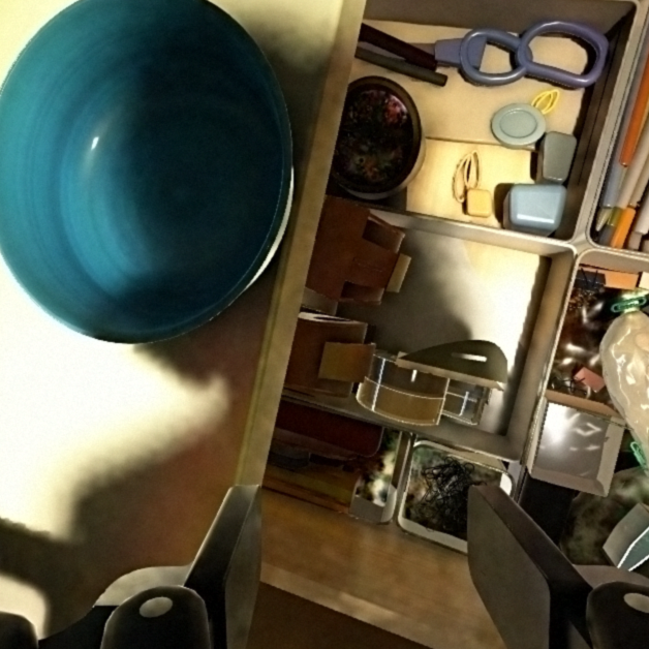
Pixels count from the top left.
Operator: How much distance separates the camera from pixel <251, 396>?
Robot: 7.5 in
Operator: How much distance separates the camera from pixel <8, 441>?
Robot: 8.7 in
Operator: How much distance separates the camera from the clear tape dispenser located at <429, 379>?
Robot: 12.6 in
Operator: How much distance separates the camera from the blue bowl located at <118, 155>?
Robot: 7.6 in
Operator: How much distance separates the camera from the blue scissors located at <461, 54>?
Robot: 13.1 in
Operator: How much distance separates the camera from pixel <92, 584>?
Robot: 8.4 in
